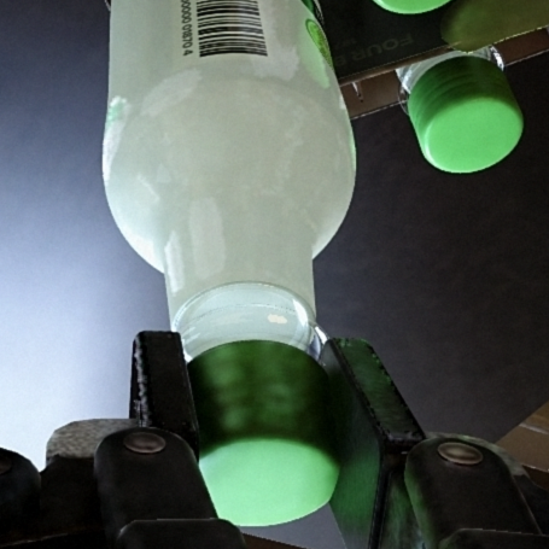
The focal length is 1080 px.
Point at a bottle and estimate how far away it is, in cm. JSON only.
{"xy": [247, 203], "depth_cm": 18.3}
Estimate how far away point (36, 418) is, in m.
0.632
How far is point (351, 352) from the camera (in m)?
0.162
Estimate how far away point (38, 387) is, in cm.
61.1
